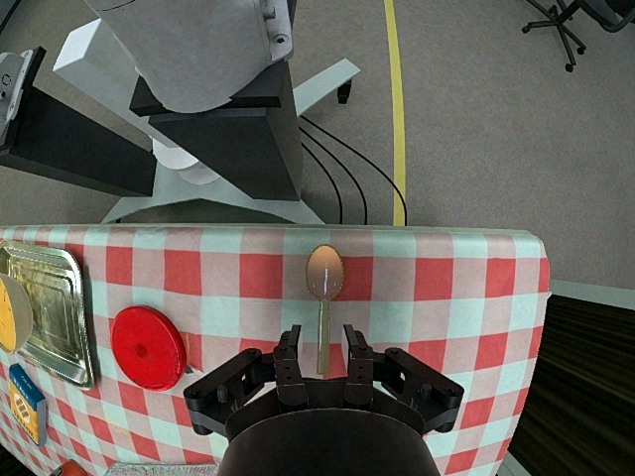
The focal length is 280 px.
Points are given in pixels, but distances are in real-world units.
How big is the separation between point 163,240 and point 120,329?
111mm

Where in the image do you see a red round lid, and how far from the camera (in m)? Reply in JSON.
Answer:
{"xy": [147, 345], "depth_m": 0.233}

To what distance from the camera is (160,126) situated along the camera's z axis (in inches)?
10.53

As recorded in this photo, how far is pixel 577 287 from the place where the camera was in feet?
2.435

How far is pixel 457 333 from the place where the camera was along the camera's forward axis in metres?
0.247

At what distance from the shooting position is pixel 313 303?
24.8cm

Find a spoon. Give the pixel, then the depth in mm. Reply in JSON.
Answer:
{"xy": [321, 275], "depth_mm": 248}

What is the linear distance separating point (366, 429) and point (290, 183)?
54.0 cm

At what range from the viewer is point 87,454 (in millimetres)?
241

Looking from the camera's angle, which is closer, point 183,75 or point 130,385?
point 183,75

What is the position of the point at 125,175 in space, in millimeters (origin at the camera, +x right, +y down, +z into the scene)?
(-547, -180, 651)

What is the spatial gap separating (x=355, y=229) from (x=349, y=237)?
13 mm

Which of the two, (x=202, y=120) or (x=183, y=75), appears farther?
(x=202, y=120)

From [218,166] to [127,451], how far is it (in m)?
0.477

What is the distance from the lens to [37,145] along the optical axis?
325 mm

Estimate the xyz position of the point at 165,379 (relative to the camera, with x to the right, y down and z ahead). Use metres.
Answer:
(-0.157, 0.146, 0.233)

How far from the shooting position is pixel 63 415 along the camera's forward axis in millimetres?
243

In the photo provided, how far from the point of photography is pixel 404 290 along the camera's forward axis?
0.248 meters

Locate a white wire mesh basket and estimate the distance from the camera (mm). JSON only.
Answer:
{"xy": [171, 466], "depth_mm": 237}

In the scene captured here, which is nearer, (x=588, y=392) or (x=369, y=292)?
(x=369, y=292)

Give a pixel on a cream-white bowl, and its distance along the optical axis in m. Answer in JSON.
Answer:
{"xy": [25, 312], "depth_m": 0.213}
